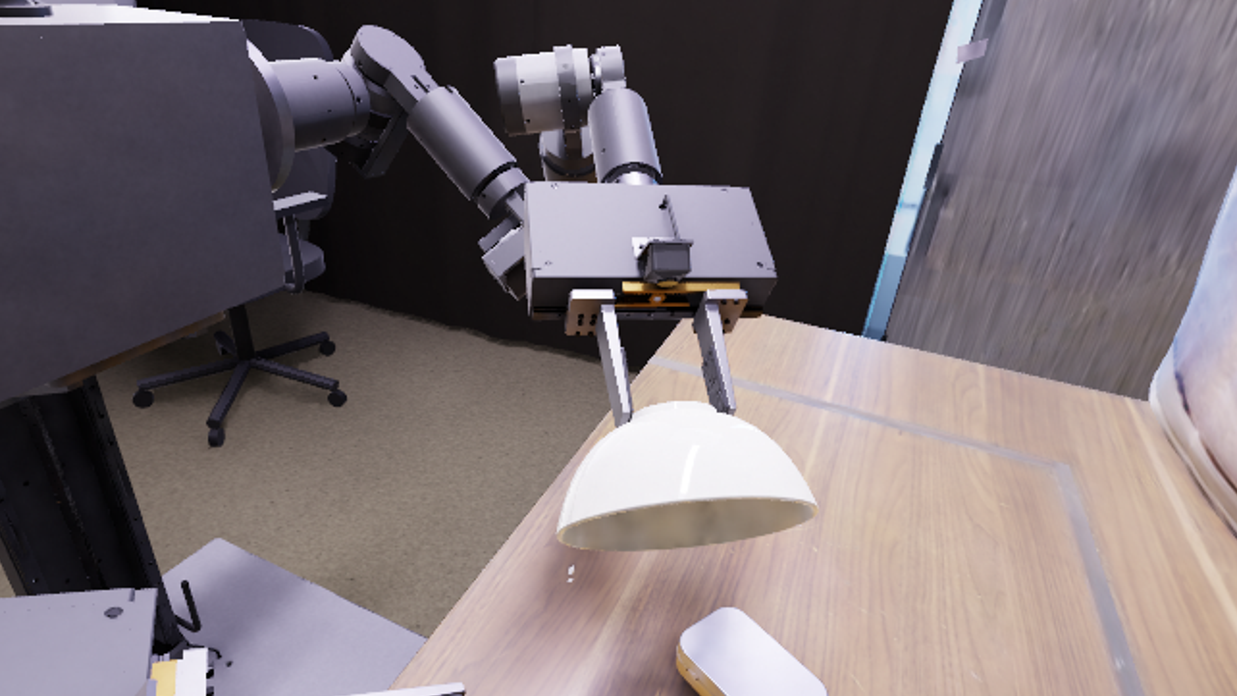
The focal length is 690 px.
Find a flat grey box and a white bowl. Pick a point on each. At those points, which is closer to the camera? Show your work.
Flat grey box: pixel (752, 685), depth ~ 44.6 cm
White bowl: pixel (642, 500), depth ~ 31.8 cm
Compare the depths: 31.8 < 44.6
Answer: white bowl
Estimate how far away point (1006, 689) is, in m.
0.48
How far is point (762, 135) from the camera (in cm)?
204.1
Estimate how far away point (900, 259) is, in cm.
210.6
